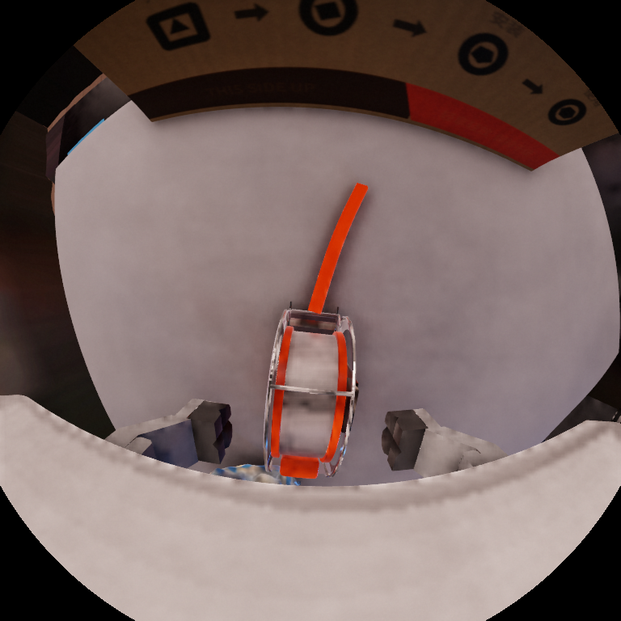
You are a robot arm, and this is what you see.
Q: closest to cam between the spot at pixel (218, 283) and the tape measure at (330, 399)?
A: The tape measure at (330, 399) is closer.
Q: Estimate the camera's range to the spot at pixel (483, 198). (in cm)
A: 11.4 cm, roughly.
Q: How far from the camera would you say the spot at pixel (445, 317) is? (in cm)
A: The camera is 12.1 cm from the spot at pixel (445, 317).
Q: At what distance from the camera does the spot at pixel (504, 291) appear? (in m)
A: It's 0.120 m away.
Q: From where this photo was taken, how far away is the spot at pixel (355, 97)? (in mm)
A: Approximately 95 mm.
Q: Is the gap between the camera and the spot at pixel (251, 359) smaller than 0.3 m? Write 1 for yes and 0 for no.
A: 1
